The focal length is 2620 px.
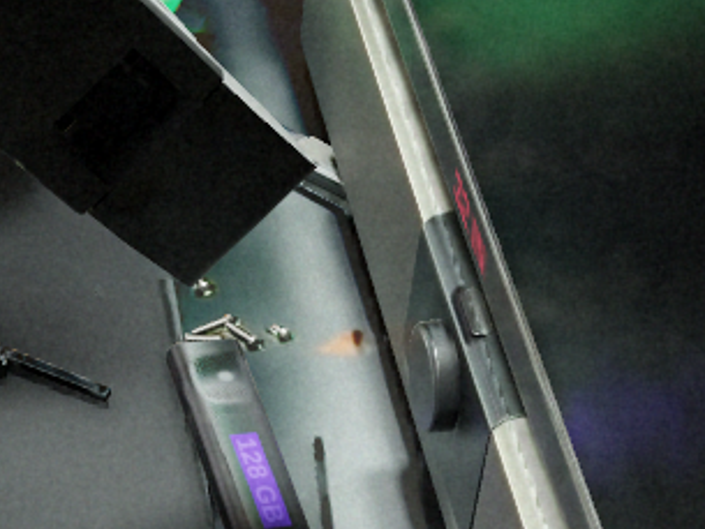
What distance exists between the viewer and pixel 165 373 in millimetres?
695

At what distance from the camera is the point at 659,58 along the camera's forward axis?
1.470ft

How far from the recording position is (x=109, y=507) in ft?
2.164

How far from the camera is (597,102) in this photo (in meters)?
0.489

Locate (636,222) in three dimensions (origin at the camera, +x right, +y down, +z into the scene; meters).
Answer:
(0.051, -0.008, 0.472)

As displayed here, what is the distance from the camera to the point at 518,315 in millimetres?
562

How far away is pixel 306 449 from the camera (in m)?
0.680

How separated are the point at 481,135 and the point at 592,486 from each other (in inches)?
3.82

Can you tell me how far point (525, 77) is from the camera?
539mm

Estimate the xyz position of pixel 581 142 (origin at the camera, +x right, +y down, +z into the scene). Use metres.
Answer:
(0.044, -0.024, 0.502)

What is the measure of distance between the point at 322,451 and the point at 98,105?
0.614 ft

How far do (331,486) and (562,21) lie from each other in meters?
0.200

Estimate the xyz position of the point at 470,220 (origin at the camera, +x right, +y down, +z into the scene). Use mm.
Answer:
(27, -10, 597)

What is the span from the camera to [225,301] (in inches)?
28.28

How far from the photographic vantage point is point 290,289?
72.3 cm

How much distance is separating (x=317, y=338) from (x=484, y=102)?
149 millimetres
